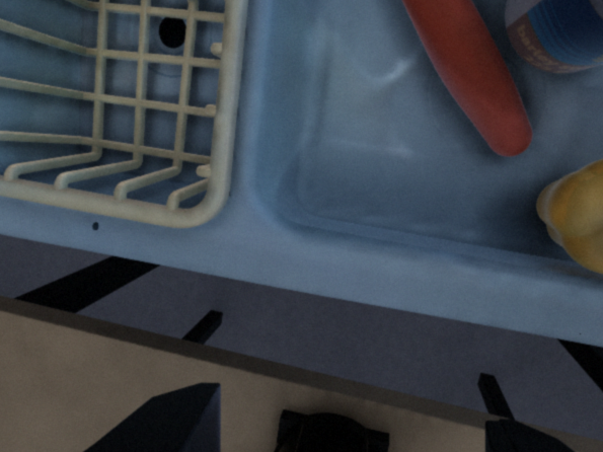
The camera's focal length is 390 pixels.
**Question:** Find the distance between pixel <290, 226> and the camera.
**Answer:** ~17.9 centimetres

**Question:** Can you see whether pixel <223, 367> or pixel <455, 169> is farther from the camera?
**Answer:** Pixel <223, 367>

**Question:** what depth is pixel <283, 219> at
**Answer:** ~18.1 centimetres

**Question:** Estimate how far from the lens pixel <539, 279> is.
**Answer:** ~16.0 centimetres

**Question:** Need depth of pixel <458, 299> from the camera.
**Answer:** ~16.7 centimetres

